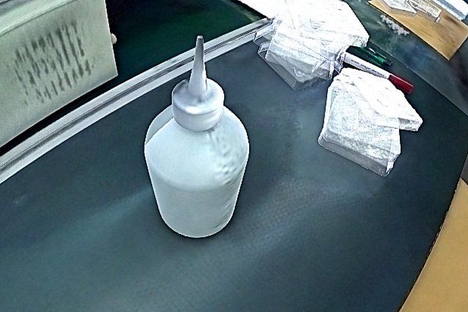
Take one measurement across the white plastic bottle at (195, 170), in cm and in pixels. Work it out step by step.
True span ≈ 6.8 cm
Edges: (148, 170), (244, 172)
Span in pixels = √((244 − 148)² + (172 − 170)²) = 96 px
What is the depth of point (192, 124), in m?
0.176
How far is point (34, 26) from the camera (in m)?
0.247
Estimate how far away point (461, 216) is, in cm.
33.7
